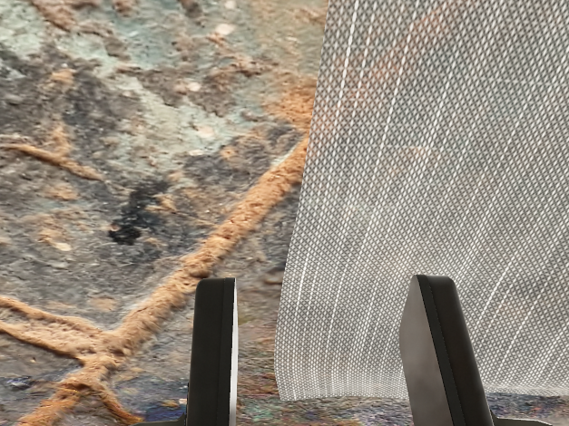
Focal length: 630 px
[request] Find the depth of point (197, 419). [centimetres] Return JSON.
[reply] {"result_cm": 9.3}
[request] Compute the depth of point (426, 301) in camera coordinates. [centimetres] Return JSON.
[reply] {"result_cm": 11.0}
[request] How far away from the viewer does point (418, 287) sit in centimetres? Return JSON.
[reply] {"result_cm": 11.3}
